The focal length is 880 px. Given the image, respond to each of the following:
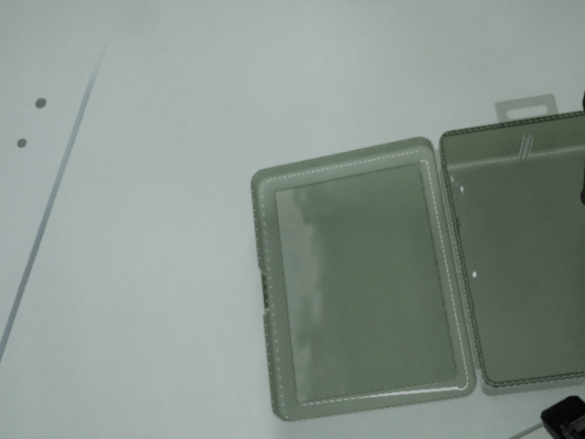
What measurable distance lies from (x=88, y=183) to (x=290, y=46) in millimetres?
173

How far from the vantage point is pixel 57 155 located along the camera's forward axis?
621mm

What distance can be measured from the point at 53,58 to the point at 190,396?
0.279m

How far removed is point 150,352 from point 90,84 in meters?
0.208

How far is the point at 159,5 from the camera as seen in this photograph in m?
0.658

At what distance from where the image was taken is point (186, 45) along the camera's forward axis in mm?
642

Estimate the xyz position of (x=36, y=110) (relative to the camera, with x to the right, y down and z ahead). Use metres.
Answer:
(-0.187, -0.080, 0.638)

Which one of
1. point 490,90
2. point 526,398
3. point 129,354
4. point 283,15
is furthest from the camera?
point 283,15

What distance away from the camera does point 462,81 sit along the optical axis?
1.978 ft

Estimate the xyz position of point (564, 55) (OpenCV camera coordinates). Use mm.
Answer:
(185, -111, 601)

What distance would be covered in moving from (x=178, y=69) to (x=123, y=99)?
45 millimetres

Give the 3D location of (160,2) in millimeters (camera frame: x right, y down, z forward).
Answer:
(-99, -163, 660)

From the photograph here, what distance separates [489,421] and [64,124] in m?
0.354

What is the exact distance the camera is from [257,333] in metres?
0.555

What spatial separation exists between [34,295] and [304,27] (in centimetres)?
26.7

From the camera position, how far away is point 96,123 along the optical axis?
0.627 m

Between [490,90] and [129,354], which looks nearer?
[129,354]

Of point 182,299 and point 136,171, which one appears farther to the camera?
point 136,171

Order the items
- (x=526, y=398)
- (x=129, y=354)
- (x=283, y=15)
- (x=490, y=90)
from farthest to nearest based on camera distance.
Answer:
(x=283, y=15), (x=490, y=90), (x=129, y=354), (x=526, y=398)

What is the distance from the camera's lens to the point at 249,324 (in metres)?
0.557

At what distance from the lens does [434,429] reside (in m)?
0.520

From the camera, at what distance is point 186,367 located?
55.2 cm

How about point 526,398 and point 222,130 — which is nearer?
point 526,398
